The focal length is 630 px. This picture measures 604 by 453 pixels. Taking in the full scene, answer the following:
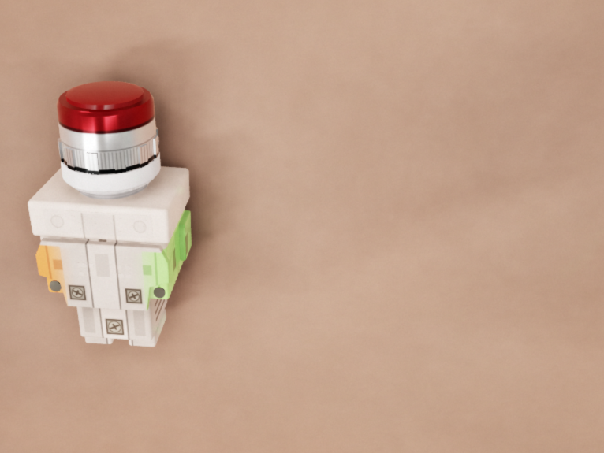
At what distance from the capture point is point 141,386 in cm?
23.3

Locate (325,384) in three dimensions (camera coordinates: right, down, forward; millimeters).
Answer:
(9, 58, 230)

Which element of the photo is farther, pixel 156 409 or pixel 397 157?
pixel 156 409

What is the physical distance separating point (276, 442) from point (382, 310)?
70mm

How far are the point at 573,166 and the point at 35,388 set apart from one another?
0.665 feet

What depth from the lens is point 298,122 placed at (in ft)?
0.629

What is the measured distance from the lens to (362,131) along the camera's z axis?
0.630 feet

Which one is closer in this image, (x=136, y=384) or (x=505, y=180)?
(x=505, y=180)

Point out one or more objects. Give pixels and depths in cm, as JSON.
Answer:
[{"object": "electrical component", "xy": [132, 217], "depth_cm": 17.2}]

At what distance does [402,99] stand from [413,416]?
0.391 feet

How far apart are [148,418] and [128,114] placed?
4.97 inches

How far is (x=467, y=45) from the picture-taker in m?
0.181

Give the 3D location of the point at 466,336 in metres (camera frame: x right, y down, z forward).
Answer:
(0.058, 0.039, 0.220)

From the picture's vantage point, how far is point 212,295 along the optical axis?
8.52 inches

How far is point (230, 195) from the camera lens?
20.2 centimetres

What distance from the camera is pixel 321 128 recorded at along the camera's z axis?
0.631 feet

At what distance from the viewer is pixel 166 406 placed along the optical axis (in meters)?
0.236
